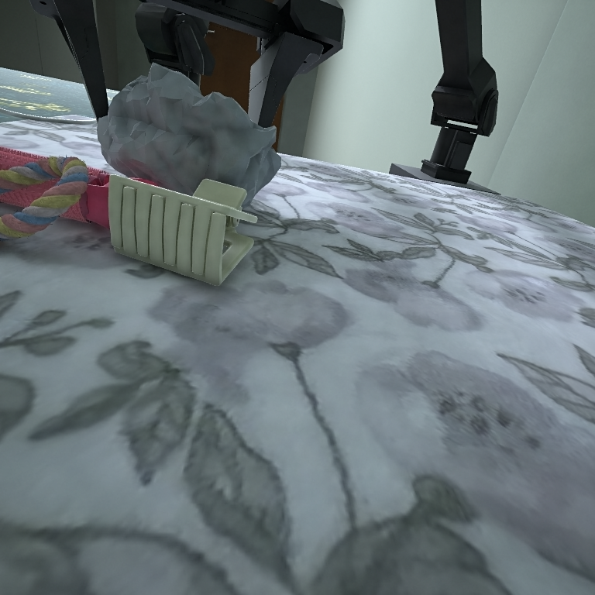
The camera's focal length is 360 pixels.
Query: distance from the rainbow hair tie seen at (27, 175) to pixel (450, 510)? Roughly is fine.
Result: Just about 19 centimetres.
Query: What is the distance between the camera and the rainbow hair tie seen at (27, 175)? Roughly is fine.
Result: 15 centimetres from the camera.
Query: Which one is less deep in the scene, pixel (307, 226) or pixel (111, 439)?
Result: Pixel (111, 439) is closest.
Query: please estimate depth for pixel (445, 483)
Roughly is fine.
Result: Estimated at 8 centimetres.
